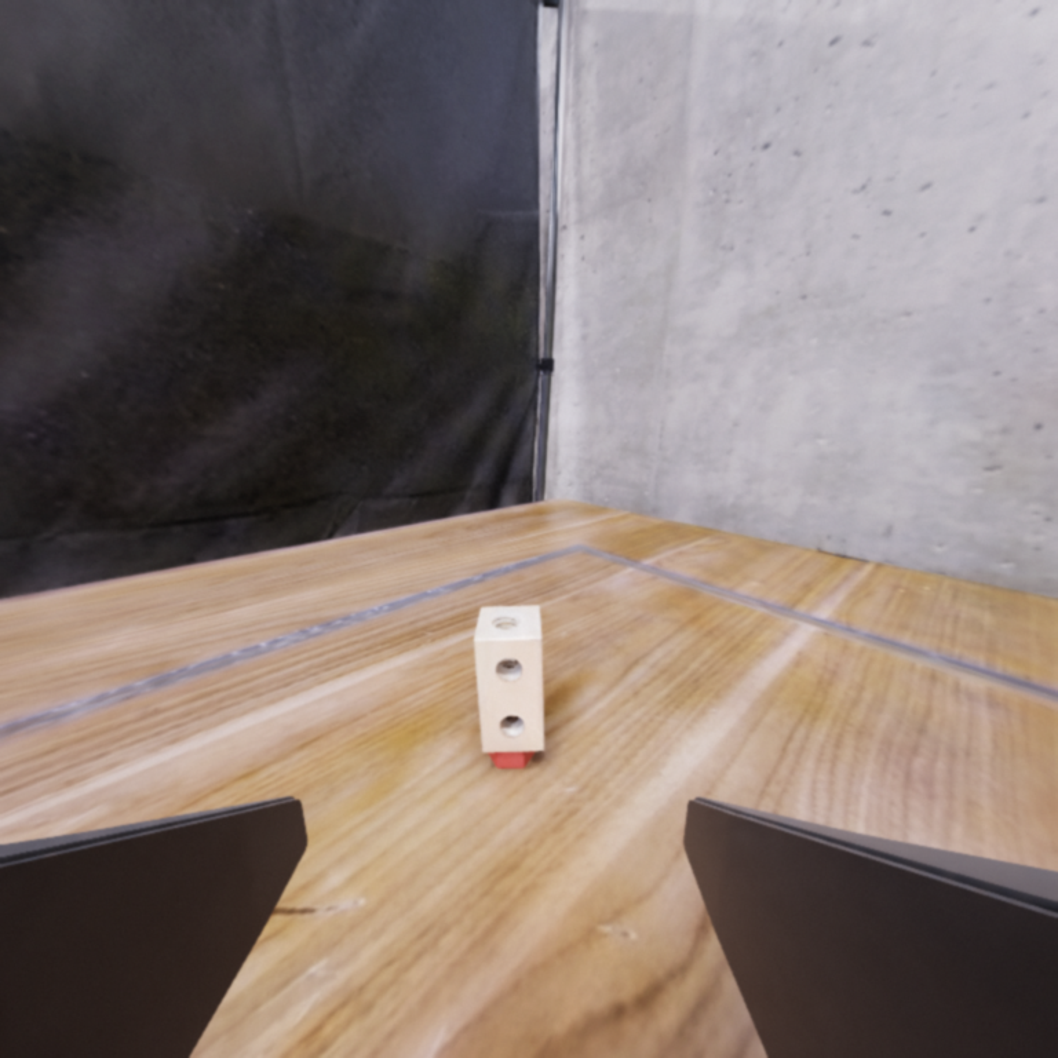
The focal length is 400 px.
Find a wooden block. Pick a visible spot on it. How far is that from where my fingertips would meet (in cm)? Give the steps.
Where the fingertips would meet: pixel (494, 818), depth ≈ 7.8 cm
Wooden block: pixel (499, 652), depth ≈ 17.3 cm
Ahead = object depth - fingertip depth = 17.3 - 7.8 = 9.5 cm
Right of the fingertips ≈ -0.6 cm
Down from the fingertips ≈ -0.3 cm
Total distance = √(ahead² + right² + down²) = √(9.5² + (-0.6)² + (-0.3)²) = 9.5 cm
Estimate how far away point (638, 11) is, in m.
0.60
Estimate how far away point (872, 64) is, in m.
0.42
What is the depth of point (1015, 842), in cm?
16.2
